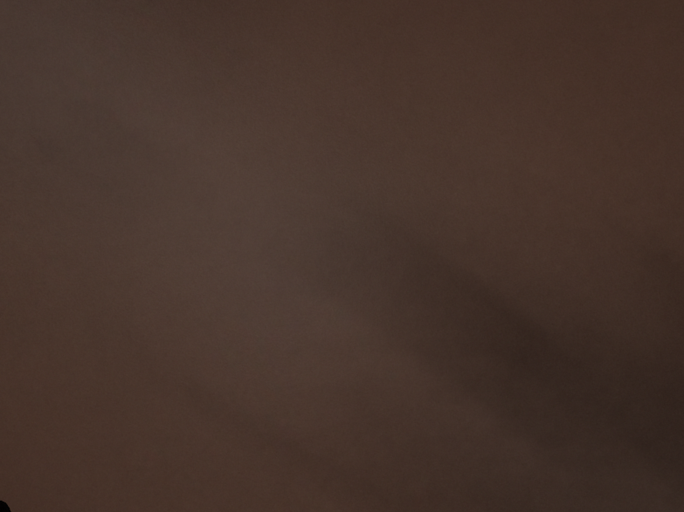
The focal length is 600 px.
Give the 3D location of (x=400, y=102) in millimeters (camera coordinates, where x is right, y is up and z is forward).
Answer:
(25, 66, 259)

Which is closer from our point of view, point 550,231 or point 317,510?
point 550,231

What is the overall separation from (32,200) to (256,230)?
10.0 cm

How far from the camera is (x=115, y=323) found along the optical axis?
28.0 cm

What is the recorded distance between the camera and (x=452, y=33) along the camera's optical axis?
0.253 metres

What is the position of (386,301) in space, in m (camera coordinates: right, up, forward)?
(0.020, -0.021, 0.273)

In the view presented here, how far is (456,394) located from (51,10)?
0.244 meters

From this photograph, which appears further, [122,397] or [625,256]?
[122,397]

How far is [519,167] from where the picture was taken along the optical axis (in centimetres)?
26.1

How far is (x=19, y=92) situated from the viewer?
0.868 feet

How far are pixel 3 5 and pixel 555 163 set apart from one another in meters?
0.245

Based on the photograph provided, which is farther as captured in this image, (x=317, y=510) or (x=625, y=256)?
(x=317, y=510)

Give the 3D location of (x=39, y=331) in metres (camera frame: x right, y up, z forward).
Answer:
(-0.139, -0.035, 0.282)

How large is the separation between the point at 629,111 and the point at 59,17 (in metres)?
0.246

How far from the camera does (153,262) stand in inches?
10.80

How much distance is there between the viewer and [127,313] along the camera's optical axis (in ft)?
0.914

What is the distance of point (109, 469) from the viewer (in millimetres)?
292

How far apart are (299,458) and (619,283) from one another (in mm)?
168

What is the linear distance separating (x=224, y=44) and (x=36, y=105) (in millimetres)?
86

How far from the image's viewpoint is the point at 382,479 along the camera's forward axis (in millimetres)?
287

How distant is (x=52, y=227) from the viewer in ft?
0.898
